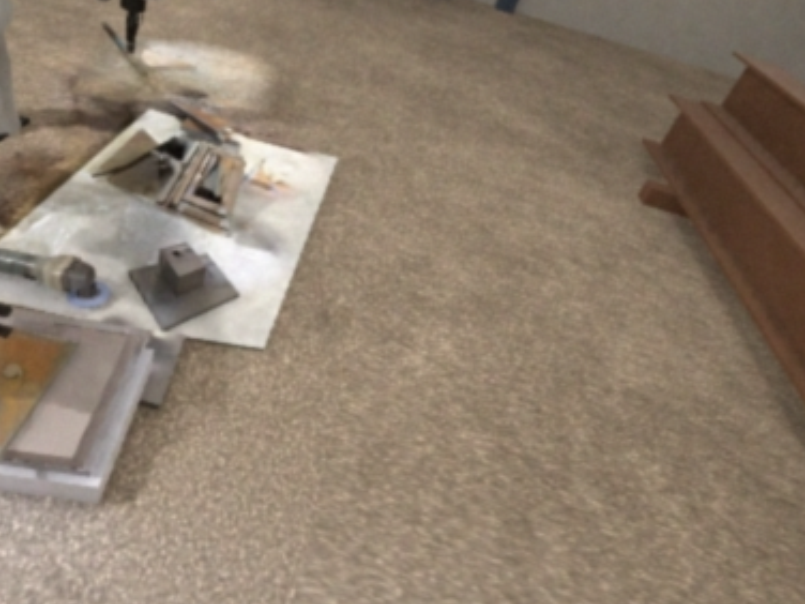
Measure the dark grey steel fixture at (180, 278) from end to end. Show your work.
True size ≈ 19.1 cm
Opposite edges: (163, 248), (201, 314)
Size in pixels = sqrt((201 - 163)^2 + (314 - 248)^2) = 76 px
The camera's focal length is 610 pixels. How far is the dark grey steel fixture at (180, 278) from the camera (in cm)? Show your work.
Depth = focal length * true size / size in pixels = 610 * 19.1 / 76 = 153.3 cm
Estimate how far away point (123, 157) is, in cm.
189.4
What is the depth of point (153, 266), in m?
1.521
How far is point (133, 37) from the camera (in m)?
1.809
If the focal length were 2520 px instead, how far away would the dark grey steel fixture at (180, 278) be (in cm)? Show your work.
Depth = focal length * true size / size in pixels = 2520 * 19.1 / 76 = 633.3 cm
